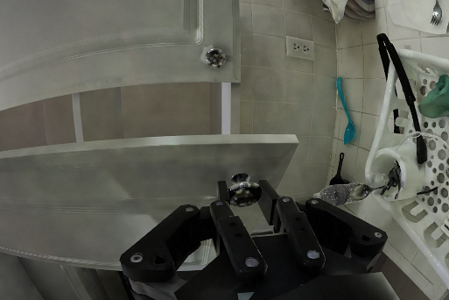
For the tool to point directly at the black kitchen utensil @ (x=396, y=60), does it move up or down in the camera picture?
Up

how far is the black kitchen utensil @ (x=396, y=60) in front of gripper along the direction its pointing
6 in

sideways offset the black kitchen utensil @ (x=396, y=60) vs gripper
Right 14 in

